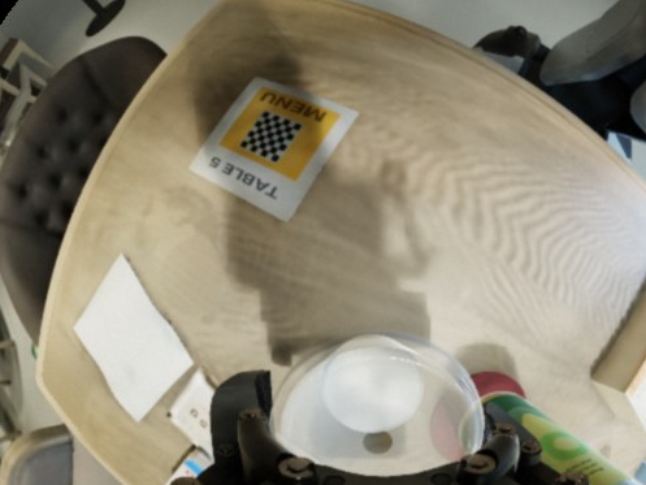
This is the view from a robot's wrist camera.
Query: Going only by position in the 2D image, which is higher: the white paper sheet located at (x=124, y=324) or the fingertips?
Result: the white paper sheet located at (x=124, y=324)
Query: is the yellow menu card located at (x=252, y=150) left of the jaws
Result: yes
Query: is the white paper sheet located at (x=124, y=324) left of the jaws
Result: yes
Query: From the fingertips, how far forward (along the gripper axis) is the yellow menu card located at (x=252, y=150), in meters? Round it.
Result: approx. 0.08 meters
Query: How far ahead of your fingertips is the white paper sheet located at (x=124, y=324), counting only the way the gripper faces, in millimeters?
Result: approx. 82 millimeters
